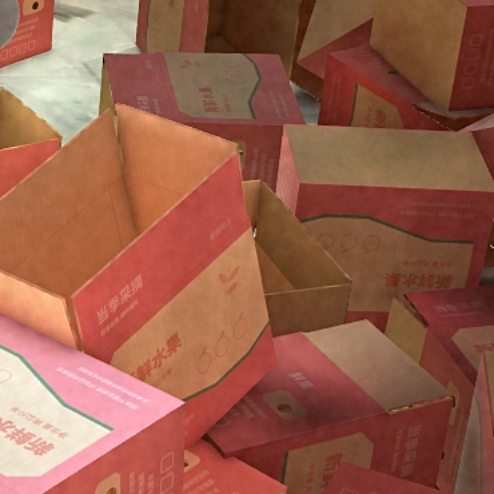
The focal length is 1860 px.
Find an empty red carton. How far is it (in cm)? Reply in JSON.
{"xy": [136, 243], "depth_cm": 172.0}
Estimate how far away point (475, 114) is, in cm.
258.1
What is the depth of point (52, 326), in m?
1.72
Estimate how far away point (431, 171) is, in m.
2.40
